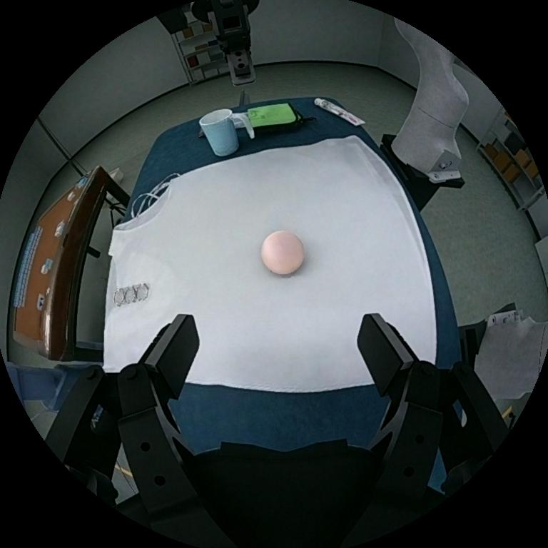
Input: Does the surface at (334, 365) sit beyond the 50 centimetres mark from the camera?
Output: No
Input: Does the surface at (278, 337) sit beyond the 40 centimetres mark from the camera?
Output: No
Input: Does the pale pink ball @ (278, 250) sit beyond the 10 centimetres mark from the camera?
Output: Yes
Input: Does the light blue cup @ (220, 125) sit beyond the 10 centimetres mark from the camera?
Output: Yes
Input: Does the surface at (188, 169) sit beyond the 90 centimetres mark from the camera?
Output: No
